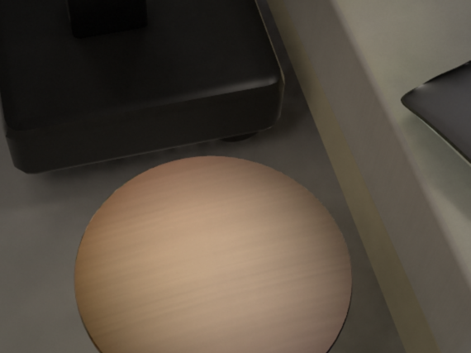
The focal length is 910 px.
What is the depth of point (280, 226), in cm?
152.1
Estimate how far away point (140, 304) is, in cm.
144.1
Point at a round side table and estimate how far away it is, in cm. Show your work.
Position in the image: (202, 304)
Edges: (74, 276), (352, 276)
Span in pixels = 352 − 74 = 278 px
Physical span ≈ 44.9 cm
Depth = focal length × physical span ÷ span in pixels = 910 × 44.9 ÷ 278 = 147.0 cm
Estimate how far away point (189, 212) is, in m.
1.53
